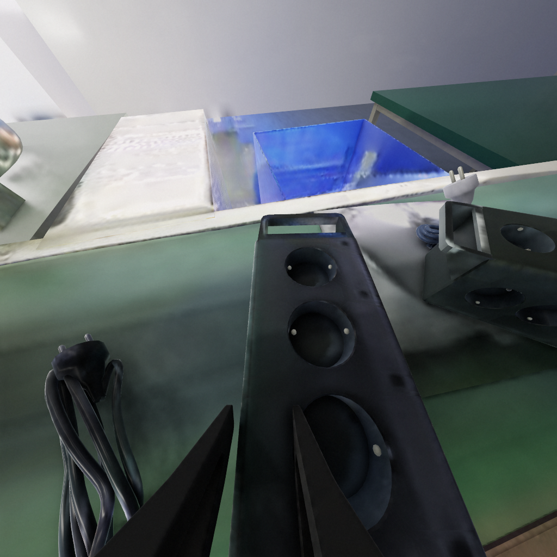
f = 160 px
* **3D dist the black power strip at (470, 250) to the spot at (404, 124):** 0.945 meters.
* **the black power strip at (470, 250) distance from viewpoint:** 0.157 meters.
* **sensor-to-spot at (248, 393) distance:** 0.080 meters.
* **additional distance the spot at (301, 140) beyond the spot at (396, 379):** 0.578 meters.
